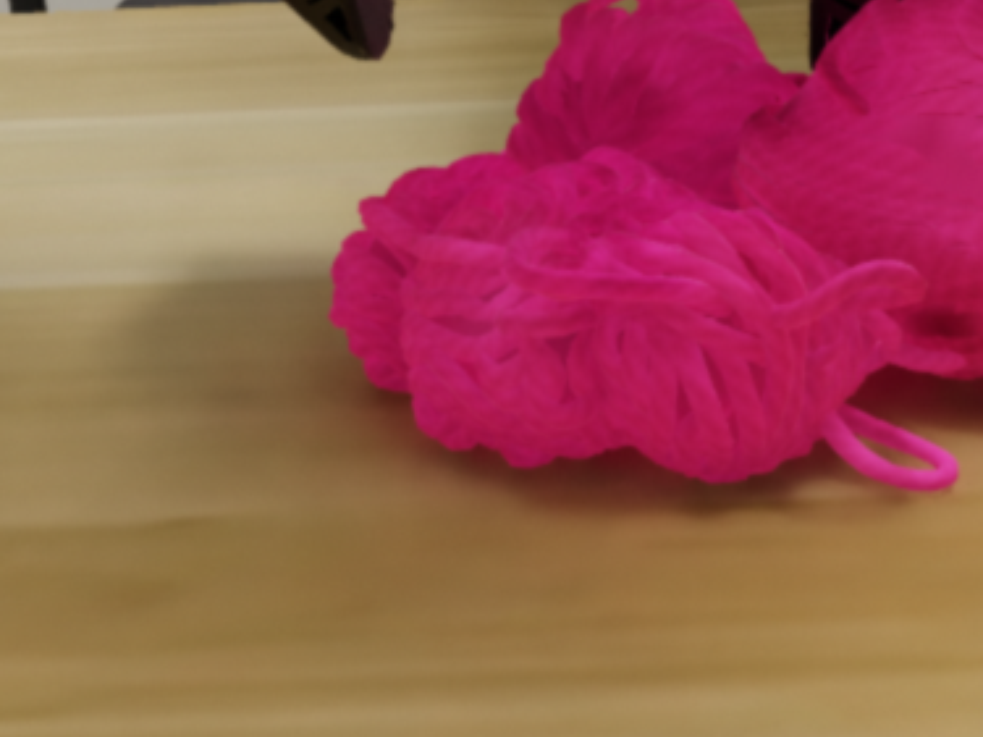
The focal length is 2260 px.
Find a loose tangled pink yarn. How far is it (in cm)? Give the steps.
Pixel: (473, 295)
Endpoints: (335, 288), (901, 334)
Size in the image = √((901 - 335)² + (334 - 288)²) = 568 px
Real size ≈ 6.3 cm
Distance from the camera = focal length · real size / size in the image = 2260 · 6.3 / 568 = 25.1 cm
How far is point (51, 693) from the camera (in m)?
0.20
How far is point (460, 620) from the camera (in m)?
0.21
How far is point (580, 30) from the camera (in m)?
0.28
